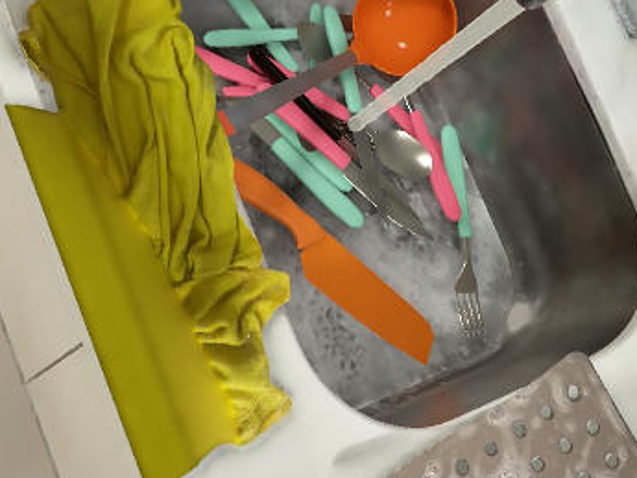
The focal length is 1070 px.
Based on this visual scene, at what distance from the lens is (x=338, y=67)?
951 mm

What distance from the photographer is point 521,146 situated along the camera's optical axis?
0.974m

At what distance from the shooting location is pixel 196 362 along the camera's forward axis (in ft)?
2.277

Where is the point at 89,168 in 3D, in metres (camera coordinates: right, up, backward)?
(-0.151, 0.046, -0.694)

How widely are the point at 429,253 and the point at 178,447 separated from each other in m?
0.405

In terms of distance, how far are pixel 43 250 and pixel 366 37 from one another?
36.5cm

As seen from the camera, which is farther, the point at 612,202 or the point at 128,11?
the point at 612,202

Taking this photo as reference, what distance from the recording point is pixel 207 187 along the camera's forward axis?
0.720 m

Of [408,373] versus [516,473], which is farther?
[408,373]

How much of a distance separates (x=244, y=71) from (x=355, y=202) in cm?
15.8

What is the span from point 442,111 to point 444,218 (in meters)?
0.105

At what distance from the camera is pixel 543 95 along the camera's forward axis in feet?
3.042

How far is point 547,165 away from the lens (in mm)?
952

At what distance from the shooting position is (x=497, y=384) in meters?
0.867

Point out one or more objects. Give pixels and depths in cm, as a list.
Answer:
- mint green handled knife [307,174]: 97.3 cm
- yellow cloth [124,187]: 70.4 cm
- orange ladle [386,6]: 101.8 cm
- metal spoon [394,146]: 100.7 cm
- large orange knife [386,310]: 97.9 cm

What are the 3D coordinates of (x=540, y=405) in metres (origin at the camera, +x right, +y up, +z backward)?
(0.159, -0.120, -0.792)

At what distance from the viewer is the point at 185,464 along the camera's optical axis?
673mm

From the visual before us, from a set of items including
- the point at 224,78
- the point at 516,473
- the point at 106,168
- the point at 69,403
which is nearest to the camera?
the point at 106,168
